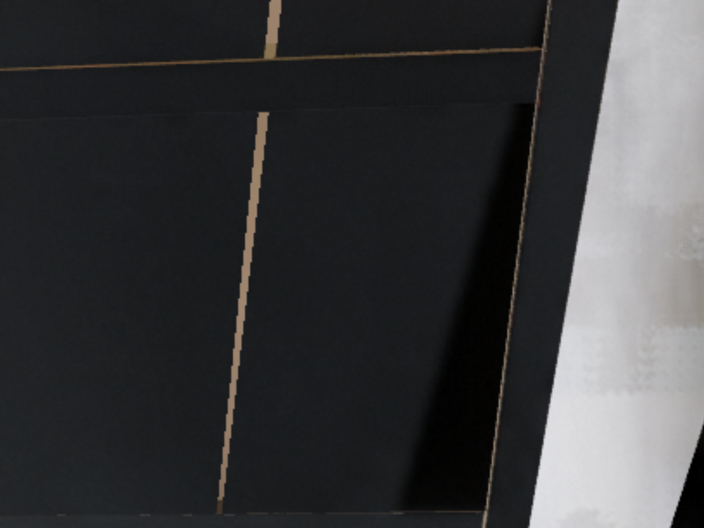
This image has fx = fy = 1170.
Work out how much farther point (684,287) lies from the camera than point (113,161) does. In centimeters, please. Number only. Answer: 10.0
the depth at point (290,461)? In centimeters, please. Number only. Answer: 40.0
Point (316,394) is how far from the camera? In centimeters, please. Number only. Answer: 37.5
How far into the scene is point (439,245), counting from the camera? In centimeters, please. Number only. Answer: 33.2
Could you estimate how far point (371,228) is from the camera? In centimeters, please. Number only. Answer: 32.7
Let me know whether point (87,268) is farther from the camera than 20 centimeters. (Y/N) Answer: Y
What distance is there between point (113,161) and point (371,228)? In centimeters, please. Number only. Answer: 7.3
